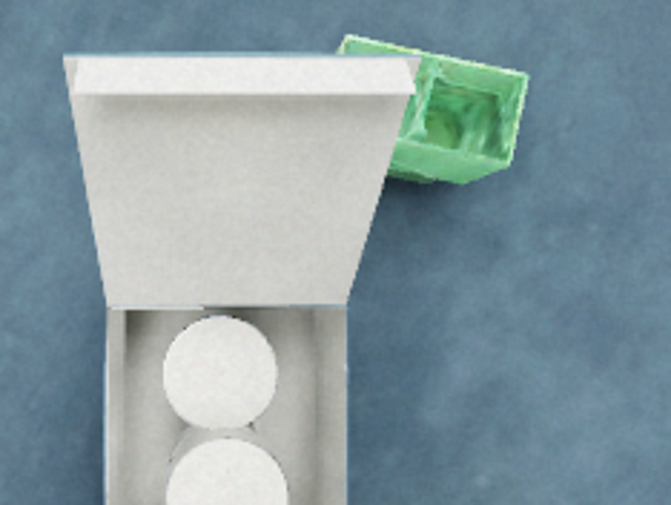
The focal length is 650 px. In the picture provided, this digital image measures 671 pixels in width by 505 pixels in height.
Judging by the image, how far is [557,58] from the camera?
30.0cm

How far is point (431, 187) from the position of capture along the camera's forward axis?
0.284 meters

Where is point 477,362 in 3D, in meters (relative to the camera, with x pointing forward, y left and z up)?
(0.283, -0.054, -0.046)

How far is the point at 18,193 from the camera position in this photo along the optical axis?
0.245 meters

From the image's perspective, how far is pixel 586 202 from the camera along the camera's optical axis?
0.298m

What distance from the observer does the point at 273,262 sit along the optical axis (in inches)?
7.02

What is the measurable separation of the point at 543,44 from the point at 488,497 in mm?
189

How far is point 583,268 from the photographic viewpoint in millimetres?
296

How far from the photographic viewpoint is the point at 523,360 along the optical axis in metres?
0.288

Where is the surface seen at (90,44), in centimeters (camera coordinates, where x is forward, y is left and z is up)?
(25.6, 10.3, 8.6)

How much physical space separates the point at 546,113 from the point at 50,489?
0.257 m

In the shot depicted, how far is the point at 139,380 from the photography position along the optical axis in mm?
230

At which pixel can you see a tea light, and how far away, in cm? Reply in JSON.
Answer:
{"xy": [210, 492], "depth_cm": 19.1}
